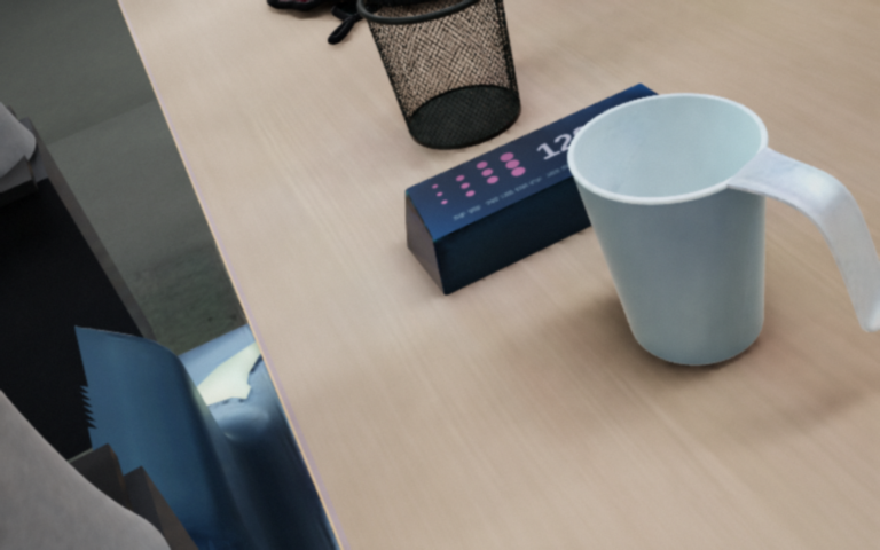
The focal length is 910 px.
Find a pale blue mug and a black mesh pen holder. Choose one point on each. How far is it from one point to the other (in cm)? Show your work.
Pale blue mug: at (676, 268), depth ~ 36.8 cm
Black mesh pen holder: at (461, 128), depth ~ 61.9 cm
Offset in the image plane ~ 12.6 cm
Depth offset = 61.9 - 36.8 = 25.1 cm
Total distance = sqrt(offset in the image plane**2 + depth offset**2) = sqrt(12.6**2 + 25.1**2) = 28.1 cm
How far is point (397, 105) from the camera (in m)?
0.67
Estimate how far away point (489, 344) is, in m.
0.45
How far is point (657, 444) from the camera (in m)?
0.38
